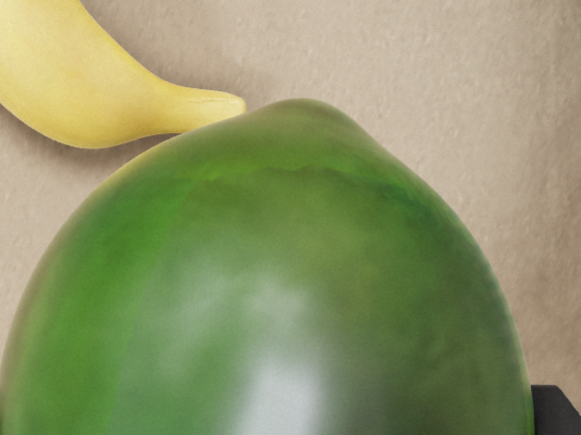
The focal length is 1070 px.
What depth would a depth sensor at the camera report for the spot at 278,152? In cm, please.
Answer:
Approx. 10.9 cm.
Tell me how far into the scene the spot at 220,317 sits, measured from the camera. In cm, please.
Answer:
Approx. 9.6 cm.
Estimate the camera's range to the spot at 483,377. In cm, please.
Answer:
Approx. 10.3 cm.
